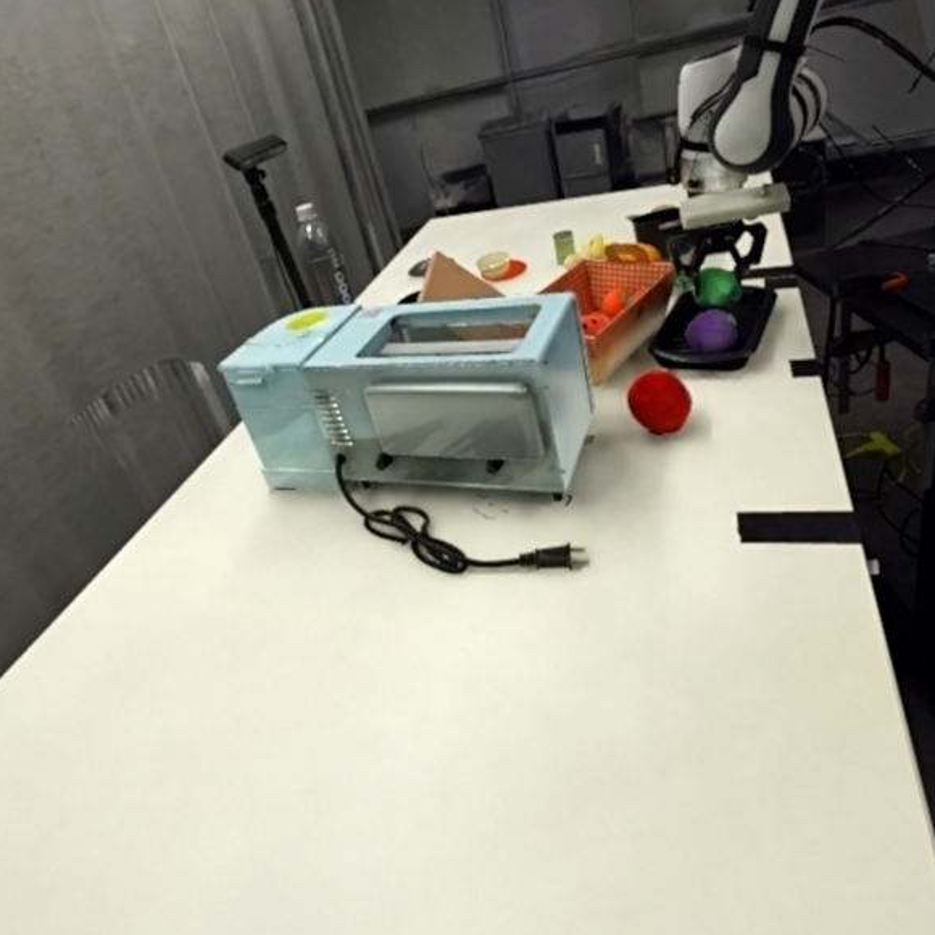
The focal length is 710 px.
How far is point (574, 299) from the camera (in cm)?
88.1
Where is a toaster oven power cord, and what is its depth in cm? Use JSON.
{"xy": [450, 566], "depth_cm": 80.0}
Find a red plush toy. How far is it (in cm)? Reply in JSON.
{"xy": [666, 410], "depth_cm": 89.3}
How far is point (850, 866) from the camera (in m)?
0.473
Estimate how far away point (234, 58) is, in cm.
223.3
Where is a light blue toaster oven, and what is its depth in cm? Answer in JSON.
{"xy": [498, 394], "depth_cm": 77.2}
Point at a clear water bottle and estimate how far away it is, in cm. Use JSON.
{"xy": [321, 242], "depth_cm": 128.6}
